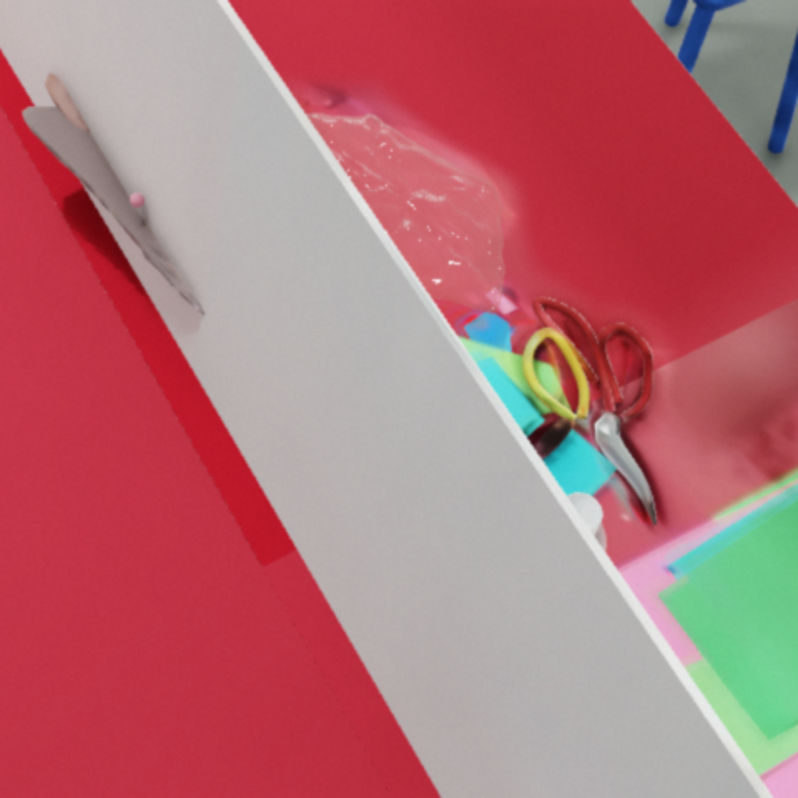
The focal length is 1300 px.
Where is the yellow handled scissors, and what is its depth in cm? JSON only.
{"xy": [554, 433], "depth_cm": 119.3}
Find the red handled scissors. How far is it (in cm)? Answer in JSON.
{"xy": [612, 444], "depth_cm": 120.8}
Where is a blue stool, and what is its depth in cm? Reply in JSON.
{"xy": [783, 107], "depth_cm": 230.3}
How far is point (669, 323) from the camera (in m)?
1.29
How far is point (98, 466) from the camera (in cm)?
111.5
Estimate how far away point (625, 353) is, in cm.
126.3
